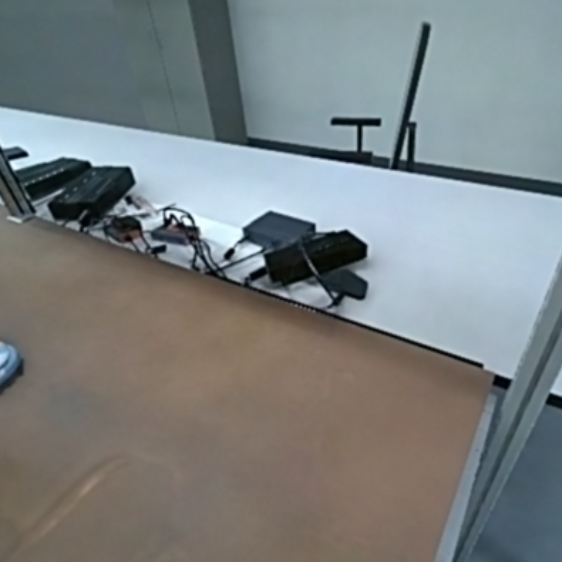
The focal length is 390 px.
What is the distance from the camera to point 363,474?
1.397ft

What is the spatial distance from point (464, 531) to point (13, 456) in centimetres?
73.2

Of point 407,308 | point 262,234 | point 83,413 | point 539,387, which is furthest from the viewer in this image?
point 262,234

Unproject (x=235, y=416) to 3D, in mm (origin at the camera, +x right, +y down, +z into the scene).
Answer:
(-51, 184, 520)

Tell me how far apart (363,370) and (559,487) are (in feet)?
3.263

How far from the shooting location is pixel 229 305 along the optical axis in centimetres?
72.7

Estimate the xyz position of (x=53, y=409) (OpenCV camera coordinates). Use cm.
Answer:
(-29.9, 18.1, 57.4)

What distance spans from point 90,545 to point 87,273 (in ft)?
1.872

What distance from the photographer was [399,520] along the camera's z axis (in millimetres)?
379

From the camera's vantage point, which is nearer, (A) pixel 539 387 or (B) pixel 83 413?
(A) pixel 539 387

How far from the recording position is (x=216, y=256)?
90.3 centimetres

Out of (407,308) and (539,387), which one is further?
(407,308)

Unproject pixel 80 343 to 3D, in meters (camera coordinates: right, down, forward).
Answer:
(-0.313, 0.109, 0.685)

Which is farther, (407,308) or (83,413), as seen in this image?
(407,308)

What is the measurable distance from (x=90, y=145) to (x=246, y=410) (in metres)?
1.590

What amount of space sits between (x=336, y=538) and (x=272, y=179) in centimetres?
107.5

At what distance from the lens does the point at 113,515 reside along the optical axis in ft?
1.427

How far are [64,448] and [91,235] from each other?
649mm

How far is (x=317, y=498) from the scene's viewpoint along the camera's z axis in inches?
16.22

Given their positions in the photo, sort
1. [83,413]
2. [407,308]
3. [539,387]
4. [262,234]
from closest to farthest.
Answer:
[539,387] < [83,413] < [407,308] < [262,234]

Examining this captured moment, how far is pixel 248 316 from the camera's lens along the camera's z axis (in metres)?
0.693

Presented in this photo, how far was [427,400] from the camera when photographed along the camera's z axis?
0.496 metres

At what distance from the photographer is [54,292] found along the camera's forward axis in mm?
824
